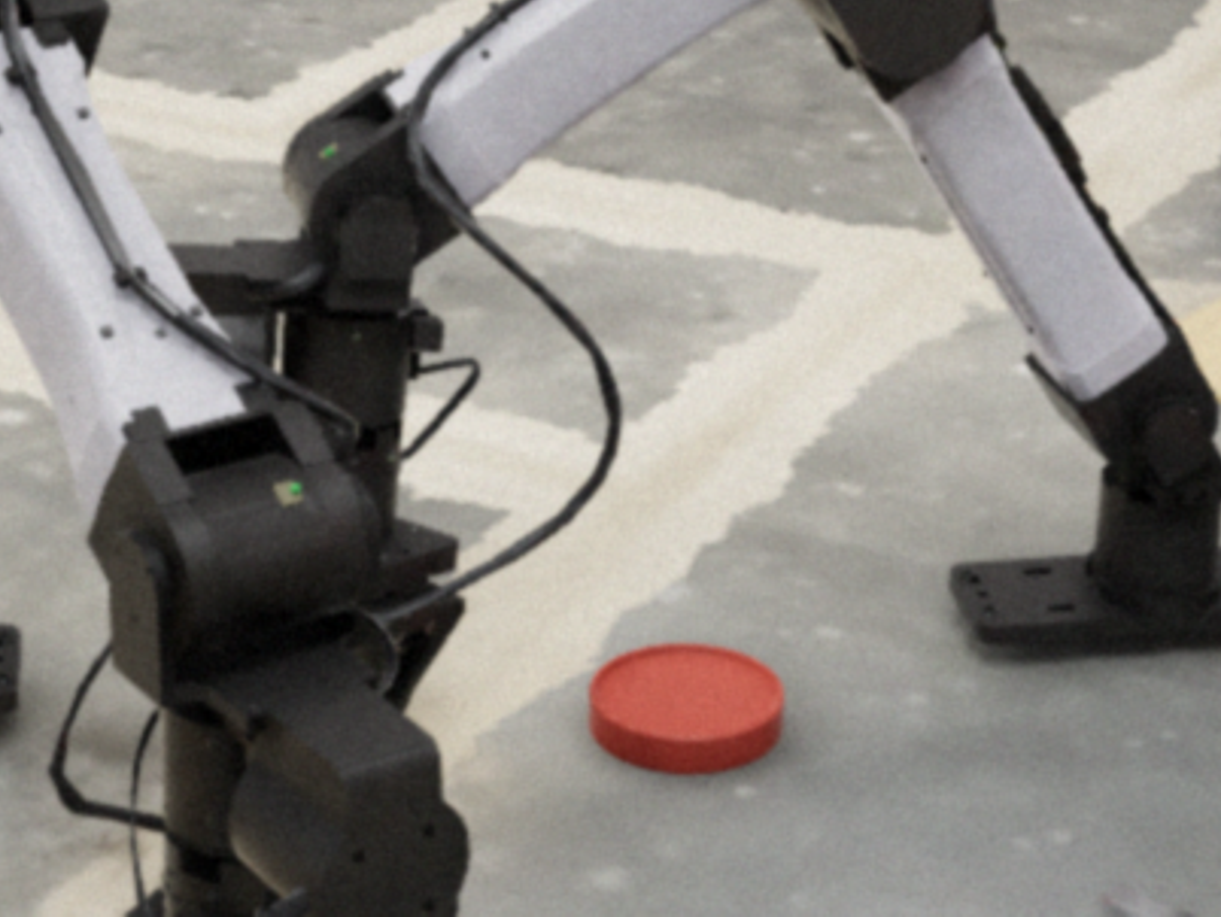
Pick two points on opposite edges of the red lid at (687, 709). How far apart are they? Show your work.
Real size ≈ 9.0 cm
Edge pixels: (589, 709), (783, 709)
Apparent size = 783 - 589 = 194 px
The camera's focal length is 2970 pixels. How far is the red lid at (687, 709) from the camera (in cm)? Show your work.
Distance from the camera = focal length · real size / apparent size = 2970 · 9.0 / 194 = 137.8 cm
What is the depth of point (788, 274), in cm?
195.7
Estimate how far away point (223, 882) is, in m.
1.005
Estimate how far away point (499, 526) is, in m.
1.595
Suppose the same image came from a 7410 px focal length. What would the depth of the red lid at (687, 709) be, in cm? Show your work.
Distance from the camera = focal length · real size / apparent size = 7410 · 9.0 / 194 = 343.8 cm
